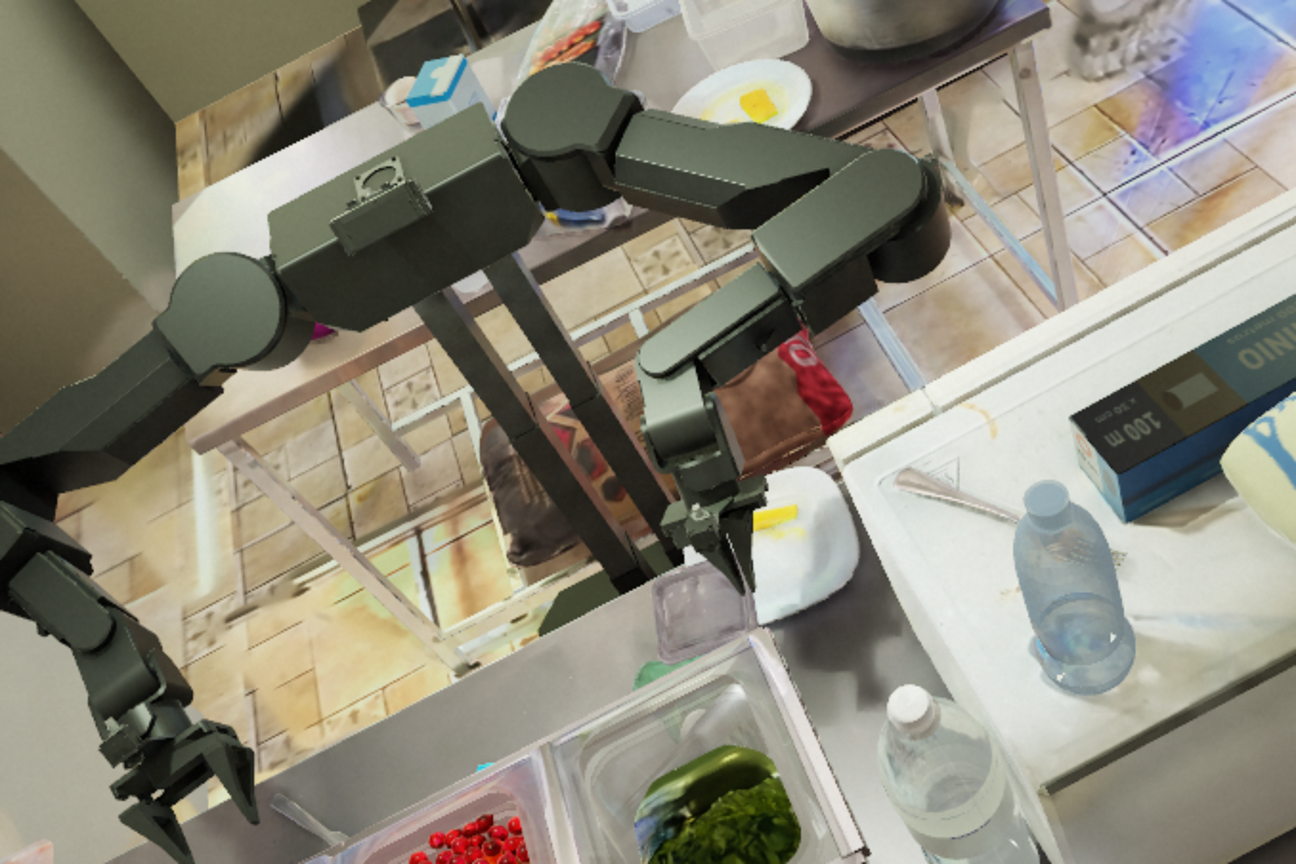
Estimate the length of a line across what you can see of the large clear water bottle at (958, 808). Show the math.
Real span ≈ 9.0 cm
Edge pixels: (910, 833), (1010, 783)
Apparent span = √((1010 - 910)² + (833 - 783)²) = 112 px
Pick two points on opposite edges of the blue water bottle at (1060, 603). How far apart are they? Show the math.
Real span ≈ 6.1 cm
Edge pixels: (1028, 611), (1119, 589)
Apparent span = √((1119 - 1028)² + (611 - 589)²) = 94 px
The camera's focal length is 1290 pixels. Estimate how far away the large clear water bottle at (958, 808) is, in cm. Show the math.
Depth = focal length × real span / apparent span = 1290 × 9.0 / 112 = 103.7 cm
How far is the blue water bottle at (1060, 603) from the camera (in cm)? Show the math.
Depth = focal length × real span / apparent span = 1290 × 6.1 / 94 = 83.7 cm
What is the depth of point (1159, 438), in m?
0.963
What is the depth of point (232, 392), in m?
2.141
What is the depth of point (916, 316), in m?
2.936
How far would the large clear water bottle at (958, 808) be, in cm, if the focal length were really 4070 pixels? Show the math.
Depth = focal length × real span / apparent span = 4070 × 9.0 / 112 = 327.1 cm
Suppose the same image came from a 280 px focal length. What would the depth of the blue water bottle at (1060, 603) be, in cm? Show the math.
Depth = focal length × real span / apparent span = 280 × 6.1 / 94 = 18.2 cm
